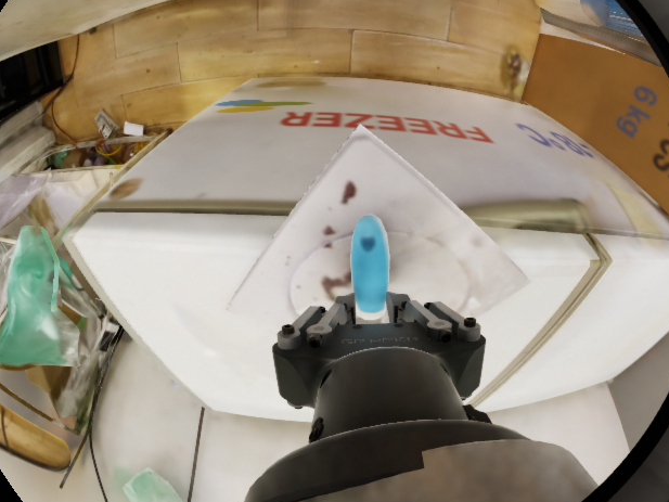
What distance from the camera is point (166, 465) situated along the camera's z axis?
505 mm

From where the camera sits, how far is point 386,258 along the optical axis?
195 mm

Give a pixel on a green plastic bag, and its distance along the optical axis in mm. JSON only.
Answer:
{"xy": [42, 322], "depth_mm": 399}

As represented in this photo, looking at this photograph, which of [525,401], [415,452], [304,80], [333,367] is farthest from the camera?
[304,80]

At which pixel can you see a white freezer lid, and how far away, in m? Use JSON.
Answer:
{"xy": [221, 362], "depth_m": 0.380}

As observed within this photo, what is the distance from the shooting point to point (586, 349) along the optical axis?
0.371 meters

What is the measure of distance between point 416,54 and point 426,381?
95.9 centimetres

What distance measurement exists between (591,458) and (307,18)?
5.071 ft

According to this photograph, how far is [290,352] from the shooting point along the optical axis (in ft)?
0.378

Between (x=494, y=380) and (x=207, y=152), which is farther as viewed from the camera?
(x=494, y=380)

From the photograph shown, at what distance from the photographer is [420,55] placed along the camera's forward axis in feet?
2.460

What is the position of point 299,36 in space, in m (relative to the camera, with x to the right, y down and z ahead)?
(-0.122, -0.649, 0.732)

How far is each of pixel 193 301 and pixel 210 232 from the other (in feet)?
0.286

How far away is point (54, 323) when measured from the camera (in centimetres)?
42.9

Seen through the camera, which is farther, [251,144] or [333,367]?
[251,144]

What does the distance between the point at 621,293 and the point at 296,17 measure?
3.321ft

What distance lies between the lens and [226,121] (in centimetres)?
45.9

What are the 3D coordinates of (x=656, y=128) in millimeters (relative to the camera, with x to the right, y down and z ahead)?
(629, -240, 290)

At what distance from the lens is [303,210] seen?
7.71 inches
